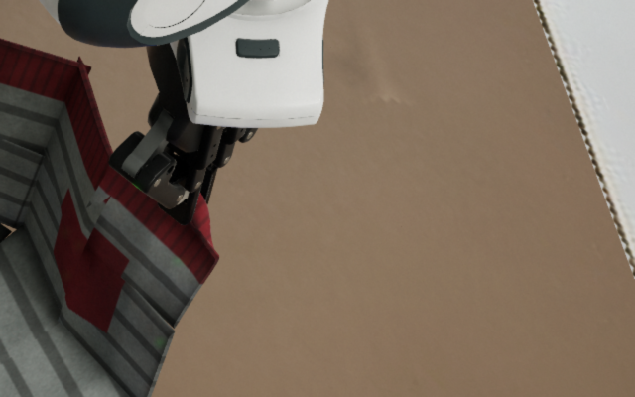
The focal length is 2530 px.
<question>If you measured from the camera, would the point at (207, 121) or the point at (627, 223) be closer?</question>
<answer>The point at (207, 121), by the look of it.</answer>
<question>If you measured from the camera, would the point at (153, 3) or the point at (218, 361) be closer?</question>
<answer>The point at (153, 3), by the look of it.</answer>
<question>The point at (256, 299) is how far from the camera? In metres, please.</question>
<answer>Its depth is about 1.69 m.</answer>
<question>How far off is the point at (491, 249) from whoever took this picture? In metres, please.</question>
<answer>It's 1.79 m away.</answer>
<question>What distance separates the point at (415, 353) from the camera? In metres, please.</question>
<answer>The point at (415, 353) sits about 1.70 m away.</answer>
